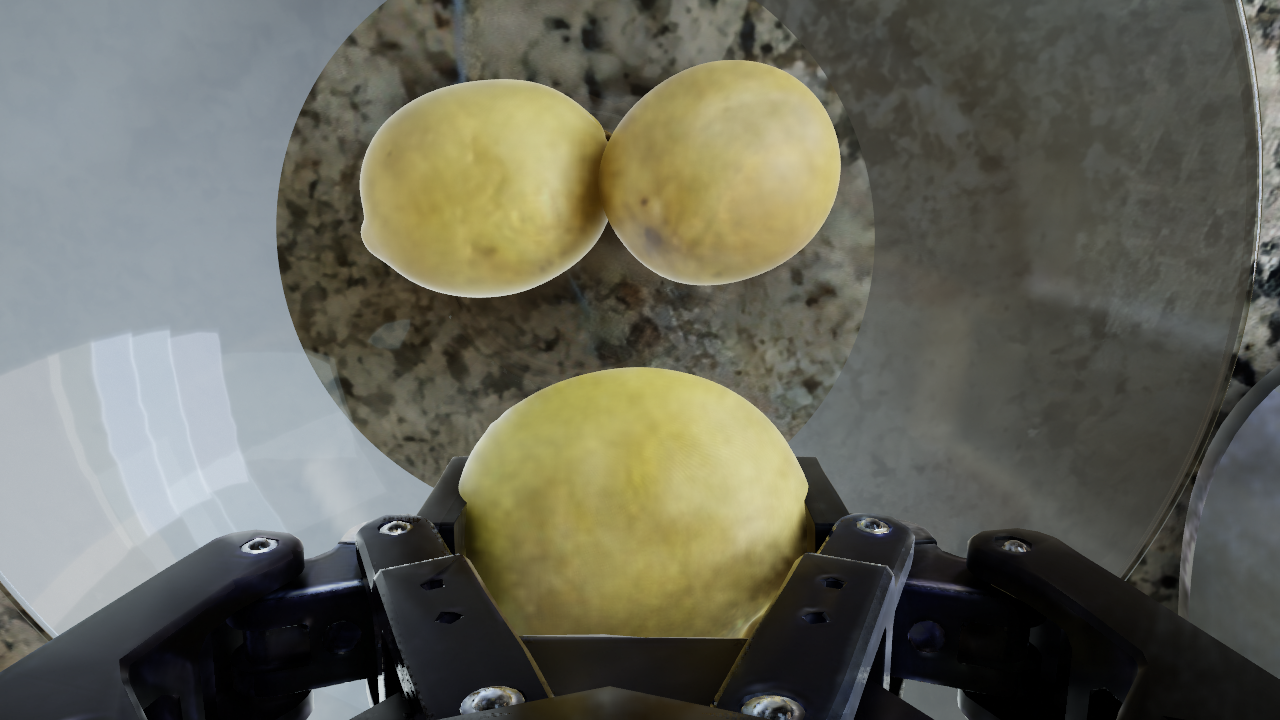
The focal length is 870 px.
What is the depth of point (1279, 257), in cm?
28.9
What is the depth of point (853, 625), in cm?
9.4
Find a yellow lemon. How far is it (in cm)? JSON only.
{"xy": [449, 151], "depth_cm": 21.2}
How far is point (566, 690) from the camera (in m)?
0.094
